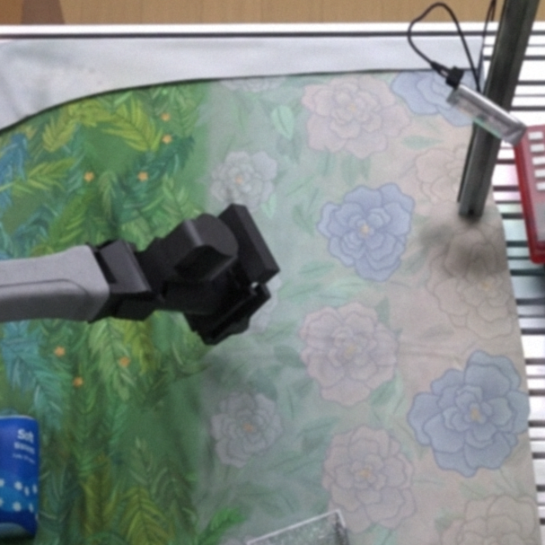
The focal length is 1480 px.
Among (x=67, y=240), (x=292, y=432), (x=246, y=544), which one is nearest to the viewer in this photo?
(x=246, y=544)

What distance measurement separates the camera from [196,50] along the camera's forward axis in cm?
200.3

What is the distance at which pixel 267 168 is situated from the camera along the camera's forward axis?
1.927 meters

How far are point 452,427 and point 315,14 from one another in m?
1.374

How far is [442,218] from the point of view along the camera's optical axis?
1.858m

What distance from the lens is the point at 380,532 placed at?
171.2 cm

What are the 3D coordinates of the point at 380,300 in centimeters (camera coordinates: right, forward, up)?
(13.4, 184.2, -3.5)

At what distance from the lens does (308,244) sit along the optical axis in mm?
1877

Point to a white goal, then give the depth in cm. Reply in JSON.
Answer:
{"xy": [343, 539], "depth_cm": 169.4}

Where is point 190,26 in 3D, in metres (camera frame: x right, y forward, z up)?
(-0.112, 2.028, 0.338)

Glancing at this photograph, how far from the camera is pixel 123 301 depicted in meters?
1.522

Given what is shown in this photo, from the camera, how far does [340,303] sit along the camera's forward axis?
1840mm

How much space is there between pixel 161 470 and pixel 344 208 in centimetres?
41.5

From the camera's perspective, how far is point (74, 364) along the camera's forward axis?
180.4cm

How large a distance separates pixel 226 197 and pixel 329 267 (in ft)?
0.544

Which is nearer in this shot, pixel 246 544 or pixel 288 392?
pixel 246 544

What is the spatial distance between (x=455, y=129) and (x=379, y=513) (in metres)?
0.533

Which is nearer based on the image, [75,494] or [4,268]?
[4,268]
